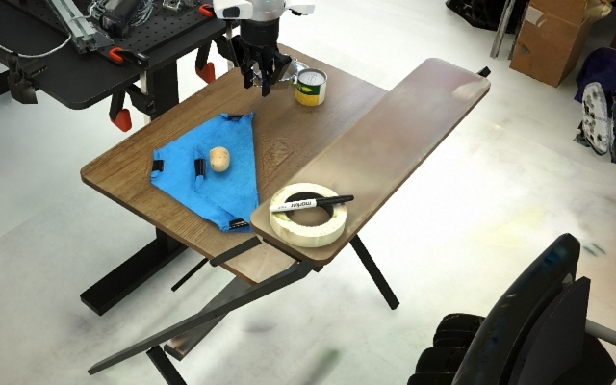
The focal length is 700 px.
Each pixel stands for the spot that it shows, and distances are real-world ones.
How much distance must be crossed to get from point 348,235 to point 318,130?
43.8cm

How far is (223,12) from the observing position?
4.143 feet

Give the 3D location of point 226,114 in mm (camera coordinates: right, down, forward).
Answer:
(-169, -163, 1452)

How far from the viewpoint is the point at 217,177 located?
1308 mm

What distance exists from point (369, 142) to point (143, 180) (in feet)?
1.385

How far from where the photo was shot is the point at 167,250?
199.0 cm

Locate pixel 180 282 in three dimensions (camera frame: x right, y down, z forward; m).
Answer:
(-0.258, 0.182, 1.415)

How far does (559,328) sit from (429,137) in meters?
0.392

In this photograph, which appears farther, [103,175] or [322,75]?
[322,75]

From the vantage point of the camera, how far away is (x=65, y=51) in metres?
1.468

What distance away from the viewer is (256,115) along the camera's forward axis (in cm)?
147.0

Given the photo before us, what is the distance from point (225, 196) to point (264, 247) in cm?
13.6

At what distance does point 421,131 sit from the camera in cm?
126.6

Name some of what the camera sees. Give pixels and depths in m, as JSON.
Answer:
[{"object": "cream masking tape roll", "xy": [306, 236], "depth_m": 1.017}, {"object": "marker", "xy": [293, 204], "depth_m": 1.046}, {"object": "beige potato", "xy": [220, 161], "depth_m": 1.294}, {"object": "can", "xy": [311, 96], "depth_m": 1.493}]

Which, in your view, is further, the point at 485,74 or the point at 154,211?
the point at 485,74

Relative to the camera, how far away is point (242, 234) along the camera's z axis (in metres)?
1.217

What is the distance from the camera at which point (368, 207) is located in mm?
1107

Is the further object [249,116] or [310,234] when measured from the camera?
[249,116]
